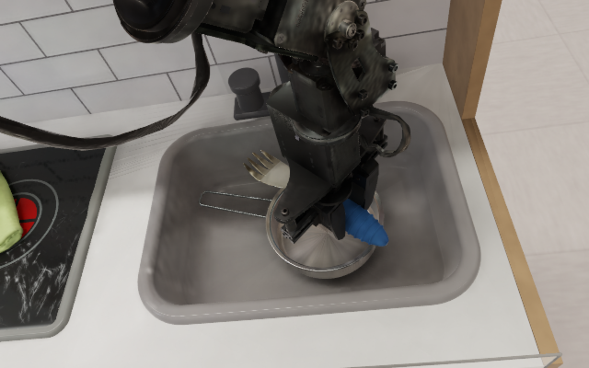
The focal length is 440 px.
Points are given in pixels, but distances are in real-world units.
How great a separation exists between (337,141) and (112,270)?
0.707ft

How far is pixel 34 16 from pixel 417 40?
0.323 meters

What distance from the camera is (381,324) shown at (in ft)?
0.925

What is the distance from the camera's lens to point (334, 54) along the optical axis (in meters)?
0.182

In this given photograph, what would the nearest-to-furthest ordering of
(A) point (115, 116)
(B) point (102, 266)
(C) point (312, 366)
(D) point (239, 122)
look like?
1. (C) point (312, 366)
2. (B) point (102, 266)
3. (D) point (239, 122)
4. (A) point (115, 116)

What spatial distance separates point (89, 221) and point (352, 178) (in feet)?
0.735

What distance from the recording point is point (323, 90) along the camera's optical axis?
0.206 metres

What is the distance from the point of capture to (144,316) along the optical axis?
12.34 inches

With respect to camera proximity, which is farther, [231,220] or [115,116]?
[115,116]

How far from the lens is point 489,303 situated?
27.8 centimetres

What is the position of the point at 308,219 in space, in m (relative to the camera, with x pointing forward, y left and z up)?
(0.277, -0.009, -0.022)

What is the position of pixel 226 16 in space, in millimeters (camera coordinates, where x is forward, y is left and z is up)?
(147, 23, 56)

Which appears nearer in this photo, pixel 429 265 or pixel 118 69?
pixel 429 265

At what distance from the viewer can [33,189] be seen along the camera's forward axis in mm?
399

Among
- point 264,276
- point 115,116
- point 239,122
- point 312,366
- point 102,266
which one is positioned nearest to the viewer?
point 312,366

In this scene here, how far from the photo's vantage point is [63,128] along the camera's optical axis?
0.447 meters

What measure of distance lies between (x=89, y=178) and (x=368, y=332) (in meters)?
0.277

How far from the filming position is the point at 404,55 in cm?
40.1

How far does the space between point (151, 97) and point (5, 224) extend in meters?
0.170

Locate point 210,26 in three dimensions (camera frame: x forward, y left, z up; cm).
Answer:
(15.1, 2.9, 5.4)

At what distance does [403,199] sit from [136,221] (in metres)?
0.231

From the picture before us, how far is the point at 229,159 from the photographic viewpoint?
0.420 meters

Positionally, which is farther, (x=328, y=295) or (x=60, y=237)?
(x=60, y=237)
